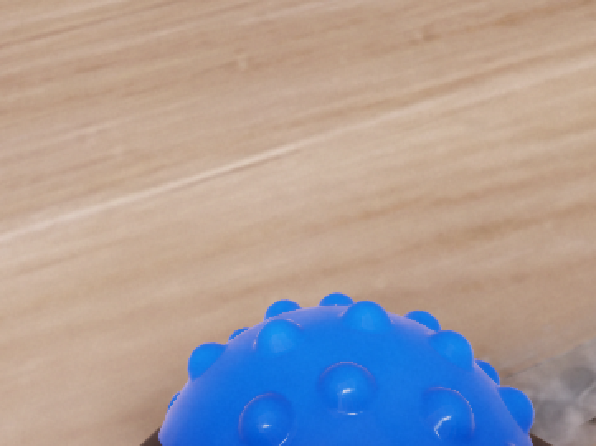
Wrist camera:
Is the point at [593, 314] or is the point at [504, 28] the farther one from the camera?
the point at [504, 28]
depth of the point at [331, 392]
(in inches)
3.6 inches
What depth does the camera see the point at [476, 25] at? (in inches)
9.7 inches
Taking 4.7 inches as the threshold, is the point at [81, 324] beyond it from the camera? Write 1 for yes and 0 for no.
1
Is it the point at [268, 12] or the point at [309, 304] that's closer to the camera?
the point at [309, 304]
